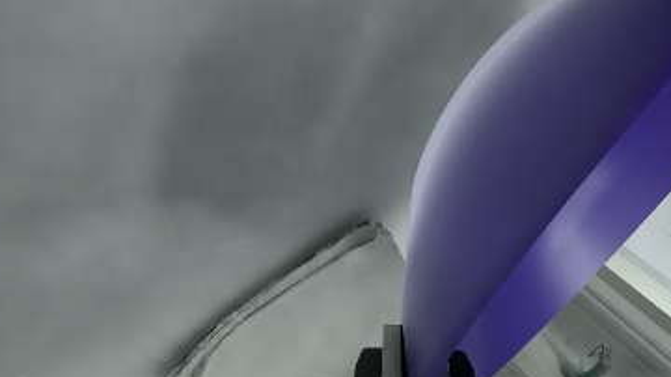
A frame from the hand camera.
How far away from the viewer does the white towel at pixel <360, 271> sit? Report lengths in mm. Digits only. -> 251
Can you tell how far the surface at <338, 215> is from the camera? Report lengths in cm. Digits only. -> 24.0
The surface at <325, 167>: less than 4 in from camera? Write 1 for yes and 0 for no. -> 0
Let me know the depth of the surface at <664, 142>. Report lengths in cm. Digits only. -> 16.9
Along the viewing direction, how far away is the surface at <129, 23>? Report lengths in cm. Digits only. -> 11.6
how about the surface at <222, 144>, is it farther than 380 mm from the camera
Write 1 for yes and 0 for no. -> 0
